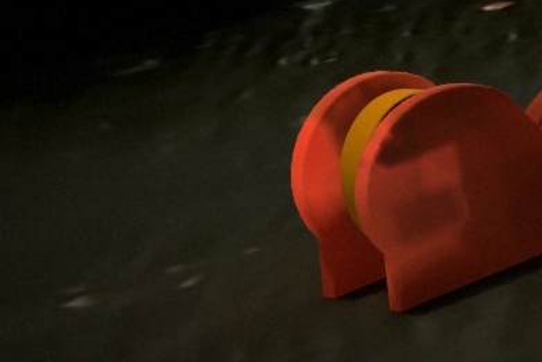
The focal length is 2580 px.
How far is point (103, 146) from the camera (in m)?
0.875
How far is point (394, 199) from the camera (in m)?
0.609
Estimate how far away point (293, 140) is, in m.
0.824
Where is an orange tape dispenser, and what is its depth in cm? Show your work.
Pixel: (453, 190)
Opposite edges: (470, 83), (540, 254)
Apparent size = √((540 − 470)² + (254 − 83)²) = 185 px
True size ≈ 4.8 cm
Depth = focal length × true size / apparent size = 2580 × 4.8 / 185 = 66.9 cm
